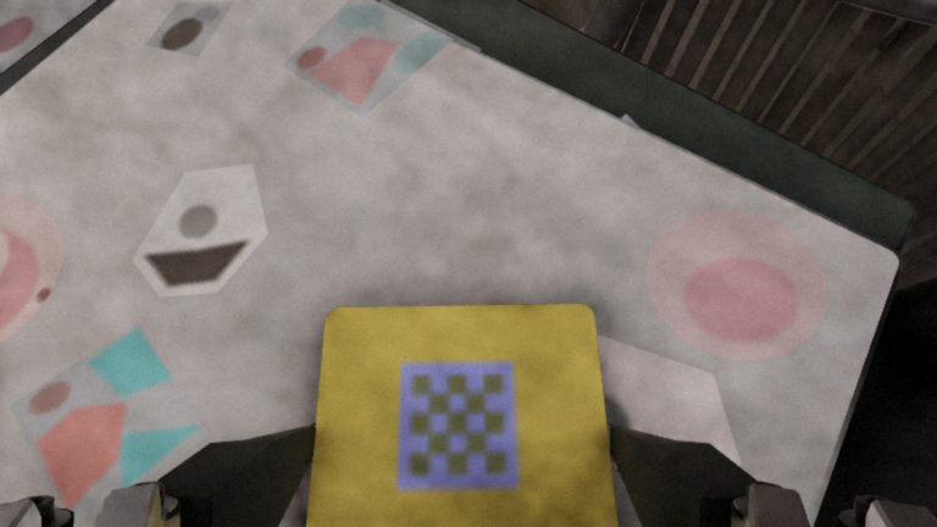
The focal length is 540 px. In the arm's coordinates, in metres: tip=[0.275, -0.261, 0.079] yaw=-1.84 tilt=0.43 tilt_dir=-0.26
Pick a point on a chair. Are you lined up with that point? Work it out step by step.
Chair: at (915, 31)
Spot straight below the gripper: (462, 429)
Gap right in the picture ~ 0.279 m
Gap up in the picture ~ 0.248 m
Picture right, in the arm's axes = (cos(yaw), sin(yaw)) = (cos(-1.84), sin(-1.84)) = (-0.266, -0.964)
Picture up, in the arm's axes = (-sin(yaw), cos(yaw)) = (0.964, -0.266)
Move = gap right * picture right + gap up * picture up = 0.279 * (-0.266, -0.964) + 0.248 * (0.964, -0.266) = (0.165, -0.335) m
New position = tip + move = (0.275, -0.261) + (0.165, -0.335) = (0.440, -0.596) m
Distance to move = sqrt(0.165**2 + (-0.335)**2) = 0.373 m
Lined up (within 0.02 m)? 0.373 >= 0.02, so no
